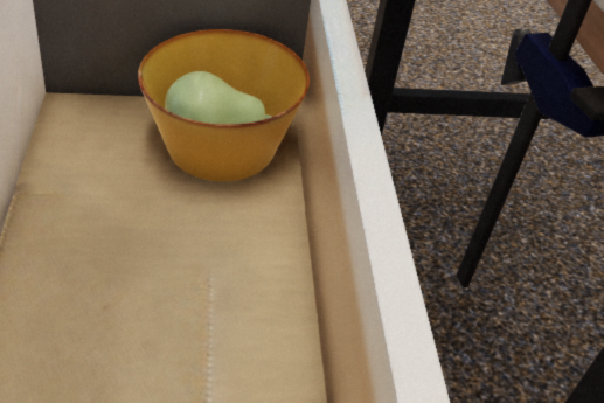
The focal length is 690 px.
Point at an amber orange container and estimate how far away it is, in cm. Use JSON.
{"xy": [198, 50], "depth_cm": 37.1}
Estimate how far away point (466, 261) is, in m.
0.442
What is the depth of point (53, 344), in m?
0.276
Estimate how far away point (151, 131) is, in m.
0.379
